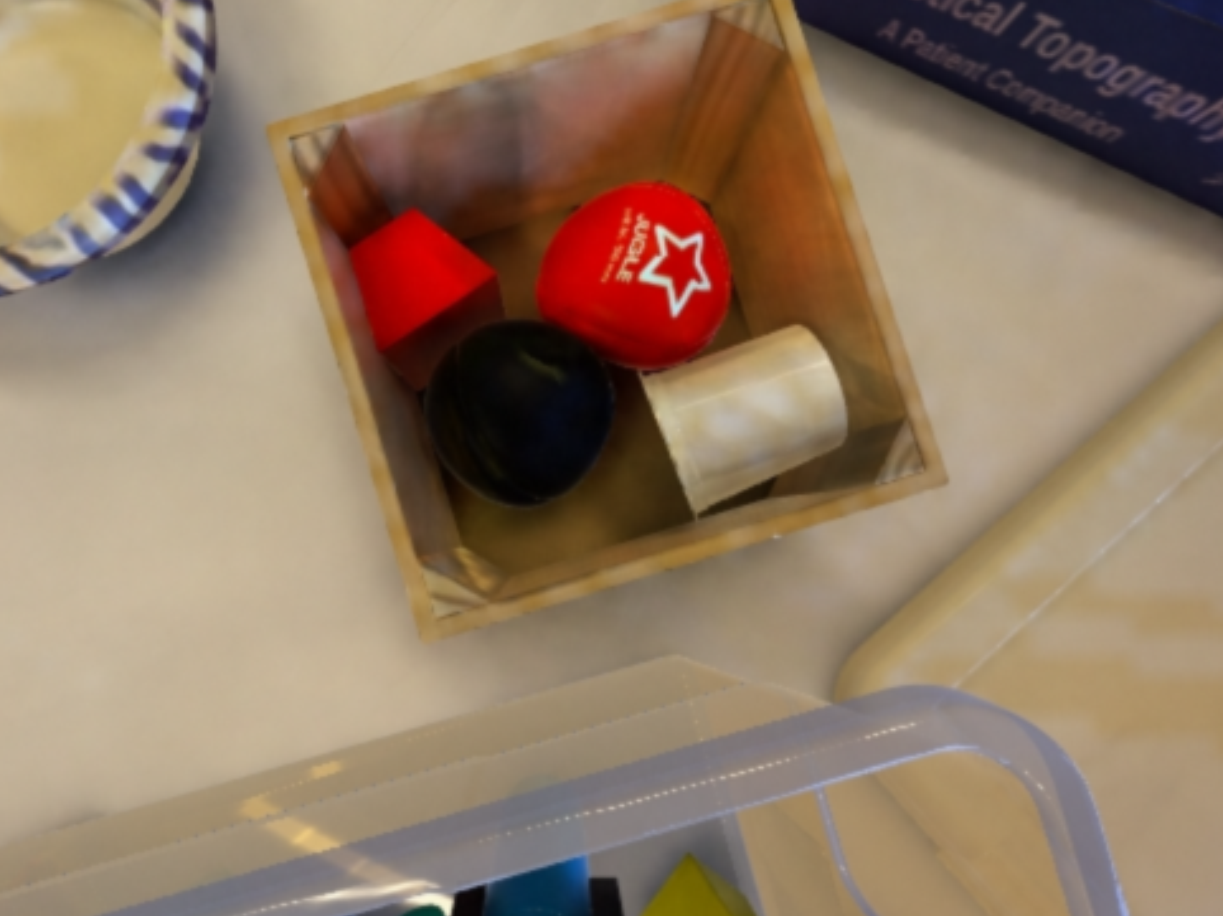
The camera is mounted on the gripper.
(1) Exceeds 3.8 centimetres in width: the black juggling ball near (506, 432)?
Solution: yes
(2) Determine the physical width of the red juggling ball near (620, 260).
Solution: 5.3 centimetres
